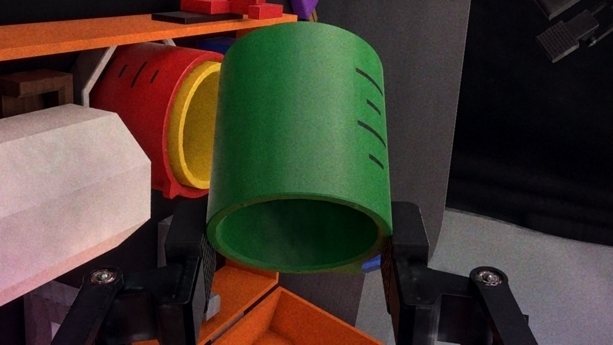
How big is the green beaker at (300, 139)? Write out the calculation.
Physical span ≈ 5.8 cm
Edges: (298, 273), (303, 21)
Apparent span = √((303 - 298)² + (273 - 21)²) = 252 px
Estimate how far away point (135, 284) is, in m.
0.137
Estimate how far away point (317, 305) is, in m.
0.438
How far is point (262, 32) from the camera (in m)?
0.155
